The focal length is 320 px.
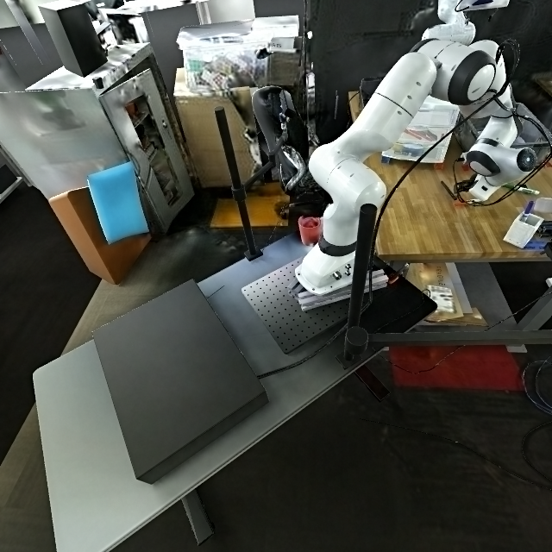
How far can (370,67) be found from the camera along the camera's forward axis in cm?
210.8

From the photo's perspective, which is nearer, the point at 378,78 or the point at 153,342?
the point at 153,342

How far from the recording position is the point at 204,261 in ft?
7.745

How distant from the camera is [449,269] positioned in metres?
1.741

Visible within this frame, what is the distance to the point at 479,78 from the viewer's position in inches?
26.54

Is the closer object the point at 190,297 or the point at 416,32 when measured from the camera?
the point at 190,297

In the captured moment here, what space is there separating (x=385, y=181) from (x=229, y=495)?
62.17 inches

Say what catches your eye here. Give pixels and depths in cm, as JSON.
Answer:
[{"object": "white pen holder", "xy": [520, 240], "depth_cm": 114.2}, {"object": "black box", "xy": [159, 414], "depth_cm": 82.4}, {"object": "red cup", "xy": [313, 229], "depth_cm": 120.4}]

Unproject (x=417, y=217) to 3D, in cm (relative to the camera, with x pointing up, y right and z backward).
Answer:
(23.9, 57.9, -131.9)

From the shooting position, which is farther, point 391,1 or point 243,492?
point 391,1

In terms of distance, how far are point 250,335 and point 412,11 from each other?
2.109 metres

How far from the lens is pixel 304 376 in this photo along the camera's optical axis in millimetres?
941

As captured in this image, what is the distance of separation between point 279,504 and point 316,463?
0.223 meters

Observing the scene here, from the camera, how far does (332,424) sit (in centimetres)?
155.2

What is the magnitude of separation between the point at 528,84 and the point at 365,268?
2469 mm

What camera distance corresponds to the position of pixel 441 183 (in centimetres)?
144.5

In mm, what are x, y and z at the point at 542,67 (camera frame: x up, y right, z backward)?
(1332, 1702, -2055)

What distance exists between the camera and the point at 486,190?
1.095 meters
